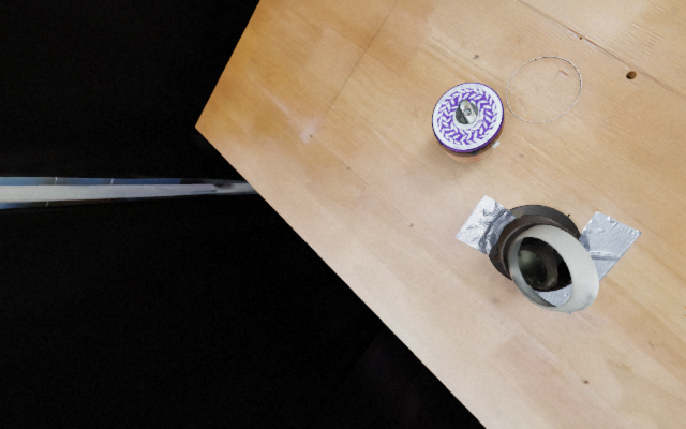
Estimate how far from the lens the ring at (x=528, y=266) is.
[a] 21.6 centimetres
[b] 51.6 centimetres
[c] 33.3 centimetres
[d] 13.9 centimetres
[c] 33.3 centimetres
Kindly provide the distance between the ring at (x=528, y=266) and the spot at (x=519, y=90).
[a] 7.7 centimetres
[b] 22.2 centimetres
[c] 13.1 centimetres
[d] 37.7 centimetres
[b] 22.2 centimetres
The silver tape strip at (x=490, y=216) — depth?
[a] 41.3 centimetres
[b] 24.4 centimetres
[a] 41.3 centimetres
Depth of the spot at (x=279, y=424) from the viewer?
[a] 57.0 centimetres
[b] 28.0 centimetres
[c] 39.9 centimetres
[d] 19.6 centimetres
[a] 57.0 centimetres
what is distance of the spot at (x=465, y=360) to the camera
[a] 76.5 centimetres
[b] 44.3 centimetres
[b] 44.3 centimetres
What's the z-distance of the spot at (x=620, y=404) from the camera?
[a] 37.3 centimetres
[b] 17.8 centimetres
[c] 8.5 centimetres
[a] 37.3 centimetres
